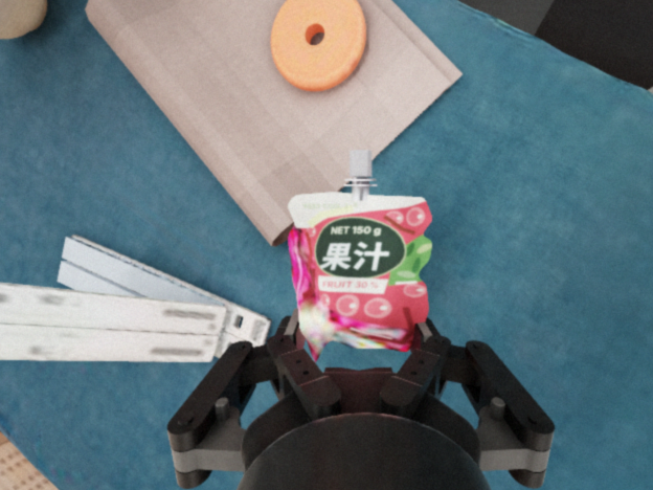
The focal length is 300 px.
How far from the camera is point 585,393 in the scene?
0.740 ft

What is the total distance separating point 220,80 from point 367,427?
1.053 ft

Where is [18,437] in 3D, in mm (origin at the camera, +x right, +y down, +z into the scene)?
(-406, 257, 432)

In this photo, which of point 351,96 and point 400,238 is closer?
point 400,238

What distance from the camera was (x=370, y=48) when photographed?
26.6 centimetres

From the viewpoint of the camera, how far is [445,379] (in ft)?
0.497

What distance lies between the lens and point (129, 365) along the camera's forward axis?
1.211 ft

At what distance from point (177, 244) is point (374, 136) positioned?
9.24 inches

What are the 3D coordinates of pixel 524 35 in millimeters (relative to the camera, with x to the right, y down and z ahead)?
(158, -165, 232)

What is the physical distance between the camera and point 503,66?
238 millimetres

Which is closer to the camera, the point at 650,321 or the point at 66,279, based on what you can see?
the point at 650,321

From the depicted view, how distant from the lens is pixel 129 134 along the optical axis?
1.164 feet

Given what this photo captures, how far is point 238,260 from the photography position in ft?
1.048

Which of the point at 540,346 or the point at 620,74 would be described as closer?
the point at 540,346

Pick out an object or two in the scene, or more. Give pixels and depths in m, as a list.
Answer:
- crumpled pouch (351, 275): 0.169 m
- orange disc (328, 69): 0.265 m
- white laptop stand (152, 313): 0.283 m

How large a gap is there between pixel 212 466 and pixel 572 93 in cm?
32.3

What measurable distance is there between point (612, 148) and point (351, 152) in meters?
0.210

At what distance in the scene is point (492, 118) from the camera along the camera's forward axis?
241 mm
